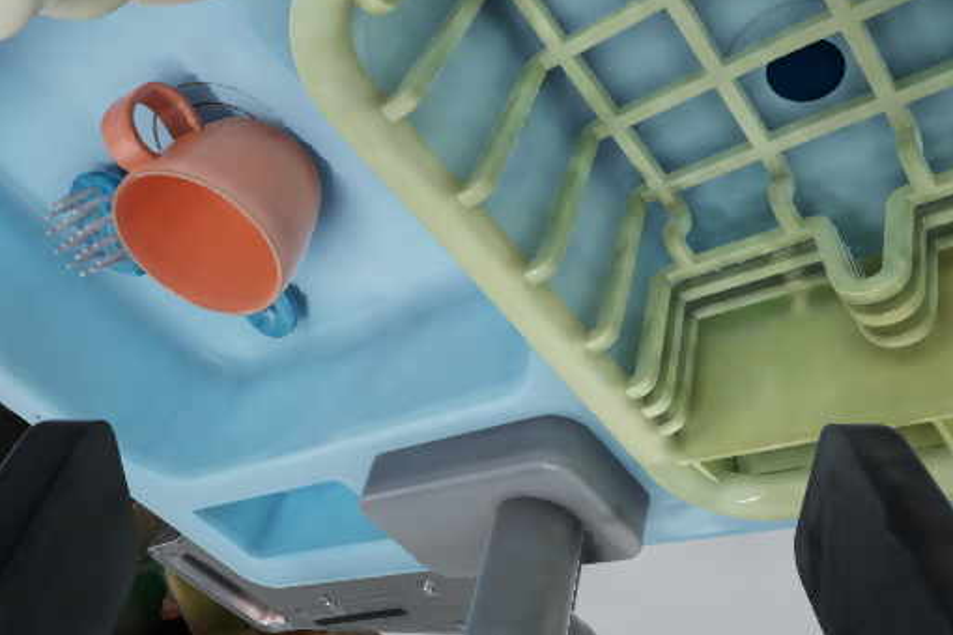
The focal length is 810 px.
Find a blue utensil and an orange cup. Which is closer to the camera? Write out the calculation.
Blue utensil: pixel (96, 206), depth ≈ 29.0 cm
Orange cup: pixel (215, 189), depth ≈ 22.9 cm
Comparison: 22.9 < 29.0
Answer: orange cup
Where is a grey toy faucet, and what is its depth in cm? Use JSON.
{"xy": [451, 518], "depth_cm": 24.3}
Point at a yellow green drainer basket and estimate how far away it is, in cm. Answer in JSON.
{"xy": [813, 344], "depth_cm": 20.6}
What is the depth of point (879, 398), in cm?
18.6
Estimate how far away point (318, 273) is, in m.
0.304
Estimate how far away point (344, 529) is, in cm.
32.1
